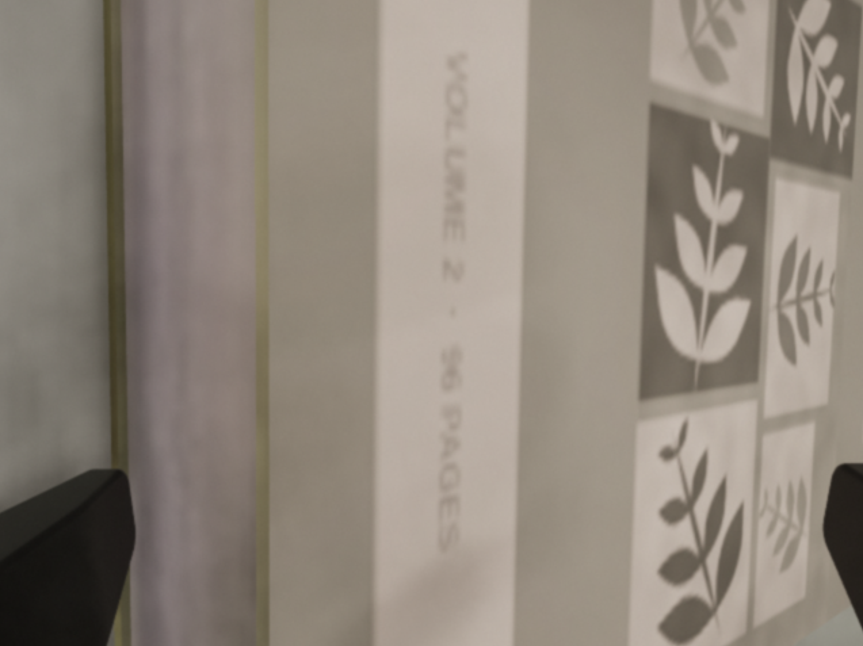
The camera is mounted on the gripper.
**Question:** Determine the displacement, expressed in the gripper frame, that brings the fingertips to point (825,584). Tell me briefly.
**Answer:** Roughly 100 mm right, 83 mm down and 101 mm forward.

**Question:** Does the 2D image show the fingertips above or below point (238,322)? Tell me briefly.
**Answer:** The fingertips appear below point (238,322) in the 2D image.

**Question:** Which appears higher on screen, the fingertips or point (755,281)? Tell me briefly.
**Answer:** Point (755,281) is higher in the frame.

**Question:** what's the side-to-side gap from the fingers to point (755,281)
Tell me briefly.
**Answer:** Best guess: 65 mm right.

